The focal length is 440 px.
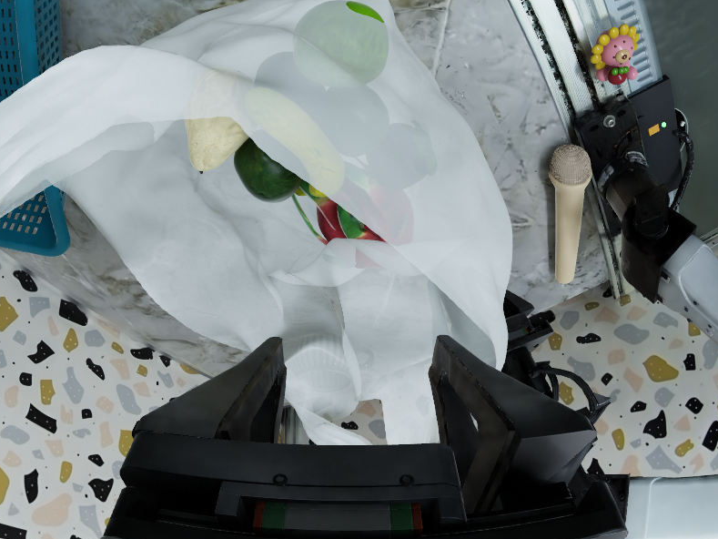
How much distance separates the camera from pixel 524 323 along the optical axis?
0.362 meters

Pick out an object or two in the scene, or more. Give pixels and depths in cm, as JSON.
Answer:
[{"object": "beige microphone", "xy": [575, 179], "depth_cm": 41.1}]

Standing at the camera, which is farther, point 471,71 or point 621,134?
point 621,134

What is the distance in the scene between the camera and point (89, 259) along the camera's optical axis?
1.747 ft

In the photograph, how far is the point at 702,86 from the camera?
0.363 metres

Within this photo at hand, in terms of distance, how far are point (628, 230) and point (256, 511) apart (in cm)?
41.0

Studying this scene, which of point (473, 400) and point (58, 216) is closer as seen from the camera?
point (473, 400)

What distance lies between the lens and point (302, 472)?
78mm

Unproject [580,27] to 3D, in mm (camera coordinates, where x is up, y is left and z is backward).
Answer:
(222, -209, -327)

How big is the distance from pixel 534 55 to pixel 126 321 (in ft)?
2.280

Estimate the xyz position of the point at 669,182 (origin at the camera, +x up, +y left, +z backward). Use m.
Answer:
(0.108, -0.407, -0.462)

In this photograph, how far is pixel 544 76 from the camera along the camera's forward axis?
0.368 metres

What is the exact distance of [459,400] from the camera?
148 millimetres

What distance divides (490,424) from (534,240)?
0.496m

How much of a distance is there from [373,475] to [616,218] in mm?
536

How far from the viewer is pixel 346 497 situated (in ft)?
0.239

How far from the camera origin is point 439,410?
14.9 cm

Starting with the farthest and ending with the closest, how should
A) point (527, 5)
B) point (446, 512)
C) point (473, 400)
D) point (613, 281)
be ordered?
point (613, 281) → point (527, 5) → point (473, 400) → point (446, 512)
